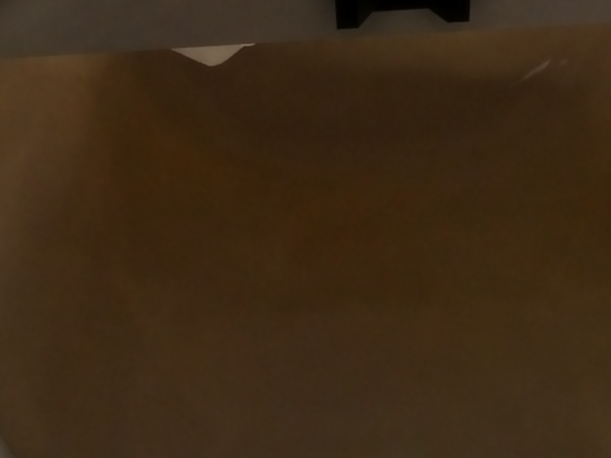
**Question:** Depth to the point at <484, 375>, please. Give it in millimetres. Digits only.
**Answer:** 181

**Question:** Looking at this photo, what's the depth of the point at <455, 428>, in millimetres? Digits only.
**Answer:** 172

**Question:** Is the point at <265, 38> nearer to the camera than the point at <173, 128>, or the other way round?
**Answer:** point at <265, 38>

